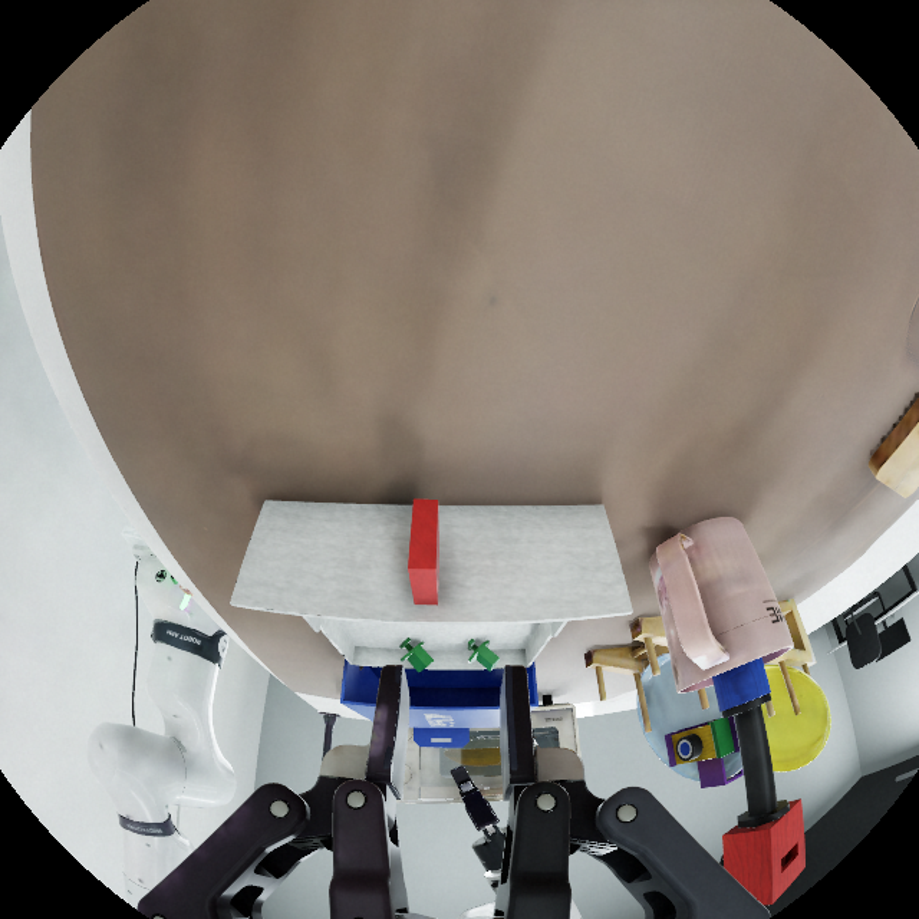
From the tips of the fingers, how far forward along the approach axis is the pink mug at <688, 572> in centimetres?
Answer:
Estimated 6.7 cm.
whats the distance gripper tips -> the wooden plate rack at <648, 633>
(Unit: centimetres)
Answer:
Estimated at 30.2 cm.
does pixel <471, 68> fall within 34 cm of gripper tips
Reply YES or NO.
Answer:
YES.
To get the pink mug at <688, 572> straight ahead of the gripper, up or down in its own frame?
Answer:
Go down.
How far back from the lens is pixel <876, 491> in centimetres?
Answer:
20.6 cm or so.
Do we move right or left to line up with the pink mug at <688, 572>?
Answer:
For the pink mug at <688, 572>, it's right.
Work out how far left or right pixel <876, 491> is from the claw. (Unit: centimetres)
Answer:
40.0 cm to the right, approximately.
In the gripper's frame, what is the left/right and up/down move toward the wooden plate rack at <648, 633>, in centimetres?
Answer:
Go 18.8 cm to the right and 18.4 cm down.
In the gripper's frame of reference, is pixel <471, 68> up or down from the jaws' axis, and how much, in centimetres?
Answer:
The gripper's vertical error to pixel <471, 68>, expressed in its own frame, is 17.3 cm up.
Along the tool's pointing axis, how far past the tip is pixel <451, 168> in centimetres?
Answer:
Roughly 4.6 cm.
